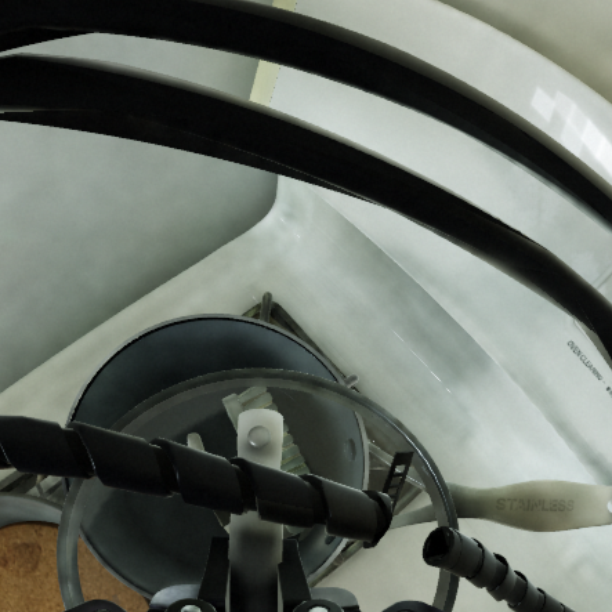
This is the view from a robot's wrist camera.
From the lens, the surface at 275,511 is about 7 cm away.
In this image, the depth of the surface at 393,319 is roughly 35 cm.
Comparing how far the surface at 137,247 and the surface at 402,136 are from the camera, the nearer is the surface at 402,136.
